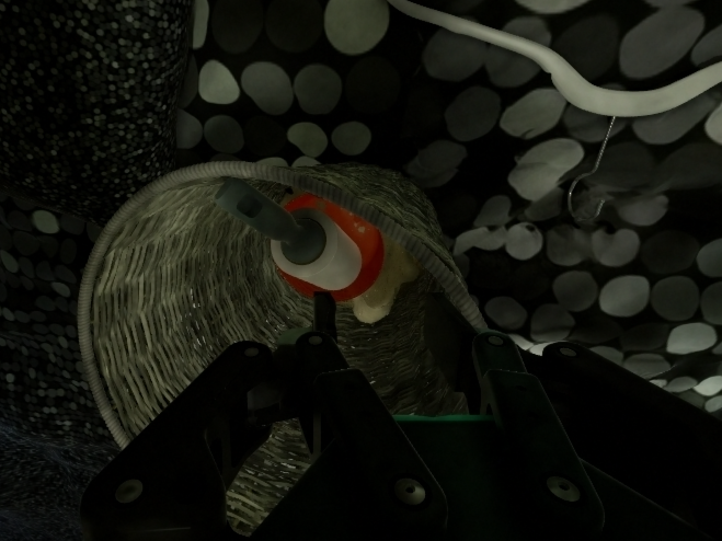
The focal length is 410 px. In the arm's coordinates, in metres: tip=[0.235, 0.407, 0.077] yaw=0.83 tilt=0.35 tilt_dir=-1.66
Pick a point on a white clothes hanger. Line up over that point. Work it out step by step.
White clothes hanger: at (574, 95)
Spot straight below the gripper: (395, 215)
Gap right in the image ≈ 0.129 m
Gap up in the image ≈ 0.060 m
Image right, in the arm's axes = (cos(yaw), sin(yaw)) = (cos(0.83), sin(0.83)) = (0.675, 0.738)
Image up, in the arm's axes = (-sin(yaw), cos(yaw)) = (-0.738, 0.675)
Move = gap right × image right + gap up × image up = 0.129 × (0.675, 0.738) + 0.060 × (-0.738, 0.675) = (0.043, 0.136) m
Goal = tip + move = (0.235, 0.407) + (0.043, 0.136) = (0.278, 0.543) m
Length of the move = √(0.043² + 0.136²) = 0.143 m
Lined up before moving (within 0.02 m)? 0.143 ≥ 0.02, so no
